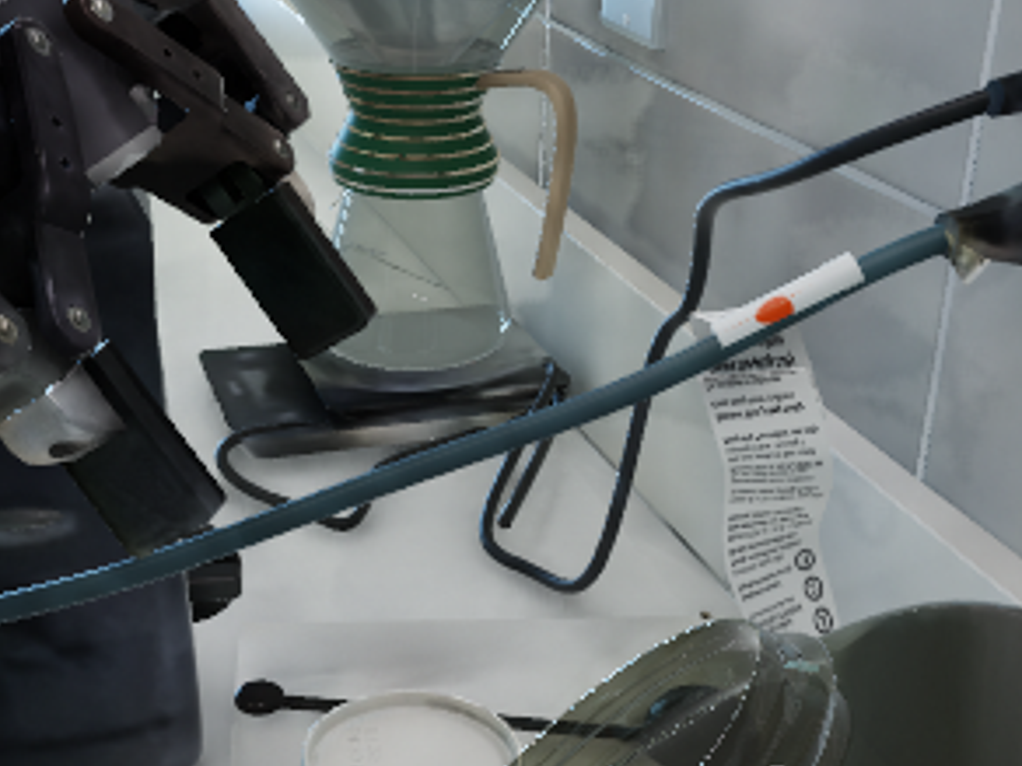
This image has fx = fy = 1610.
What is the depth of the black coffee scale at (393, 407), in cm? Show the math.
Actual span ≈ 18.1 cm
Opposite edges: (221, 405), (549, 373)
Span in the image = √((549 - 221)² + (405 - 373)²) = 330 px
Distance = focal length × actual span / span in the image = 1610 × 18.1 / 330 = 88.3 cm
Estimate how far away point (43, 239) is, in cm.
28.7
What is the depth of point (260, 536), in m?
0.478
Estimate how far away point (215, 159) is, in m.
0.357
